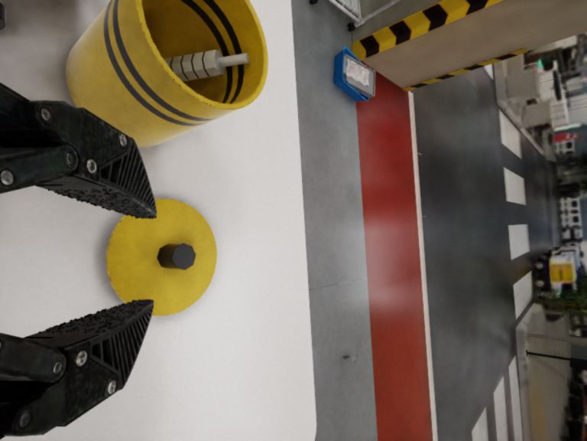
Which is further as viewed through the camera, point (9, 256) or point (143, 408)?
point (143, 408)

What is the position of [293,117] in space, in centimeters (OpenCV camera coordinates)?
(0.0, -11.8, 39.6)

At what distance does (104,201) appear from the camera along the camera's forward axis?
16.0 centimetres

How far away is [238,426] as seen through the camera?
0.31m

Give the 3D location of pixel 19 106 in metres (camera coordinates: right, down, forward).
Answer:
(-0.078, -0.032, 0.098)

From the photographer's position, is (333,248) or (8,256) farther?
(333,248)

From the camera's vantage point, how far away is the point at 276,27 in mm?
384

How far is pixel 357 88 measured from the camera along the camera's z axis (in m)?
1.98

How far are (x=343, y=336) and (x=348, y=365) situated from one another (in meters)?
0.16

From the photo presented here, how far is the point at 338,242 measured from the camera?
6.104 feet

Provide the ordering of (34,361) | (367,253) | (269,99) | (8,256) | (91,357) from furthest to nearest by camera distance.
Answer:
(367,253)
(269,99)
(8,256)
(91,357)
(34,361)

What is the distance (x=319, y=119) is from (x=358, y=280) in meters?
0.93

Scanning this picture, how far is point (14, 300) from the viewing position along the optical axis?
20.0 cm

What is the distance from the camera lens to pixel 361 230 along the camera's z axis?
2057 mm

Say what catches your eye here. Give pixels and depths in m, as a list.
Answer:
- blue bin [339, 70]: 1.897 m
- syringe [202, 70]: 0.227 m

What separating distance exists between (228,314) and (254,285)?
39 mm

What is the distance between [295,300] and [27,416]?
296mm

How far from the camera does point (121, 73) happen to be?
7.25 inches
